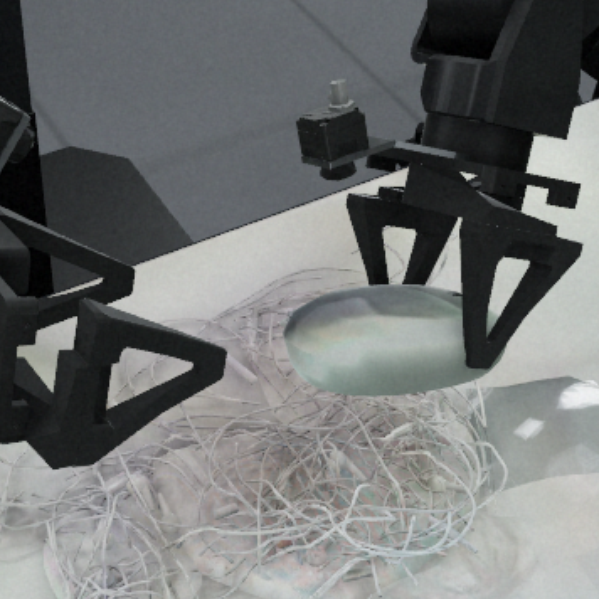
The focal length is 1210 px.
- farther item, the spot at [47, 312] vs the transparent plastic sheet at [577, 411]: the transparent plastic sheet at [577, 411]
- dist the spot at [155, 598] to the spot at [47, 312]: 18.6 cm
- the spot at [507, 241] distance to camera: 58.3 cm
- depth of the computer mouse at [345, 354]: 58.9 cm
- distance from camera to the spot at [202, 345]: 51.8 cm
- camera proximity the spot at [261, 24] vs the spot at [507, 352]: the spot at [507, 352]
- camera range to the spot at [238, 441]: 74.9 cm
